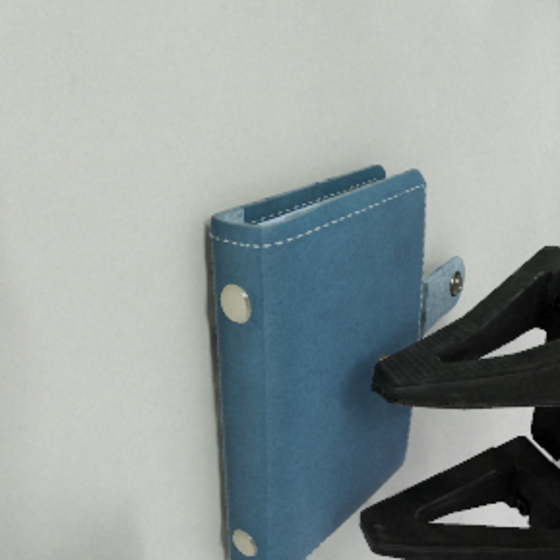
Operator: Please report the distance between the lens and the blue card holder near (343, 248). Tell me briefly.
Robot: The camera is separated from the blue card holder near (343, 248) by 0.139 m.
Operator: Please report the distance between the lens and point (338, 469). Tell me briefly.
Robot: The camera is separated from point (338, 469) by 0.163 m.
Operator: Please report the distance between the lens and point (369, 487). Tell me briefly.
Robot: The camera is separated from point (369, 487) by 0.183 m.
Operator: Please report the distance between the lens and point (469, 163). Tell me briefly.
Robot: The camera is separated from point (469, 163) by 0.246 m.
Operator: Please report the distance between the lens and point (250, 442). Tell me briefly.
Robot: The camera is separated from point (250, 442) by 0.137 m.
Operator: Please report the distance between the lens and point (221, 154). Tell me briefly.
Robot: The camera is separated from point (221, 154) by 0.128 m.
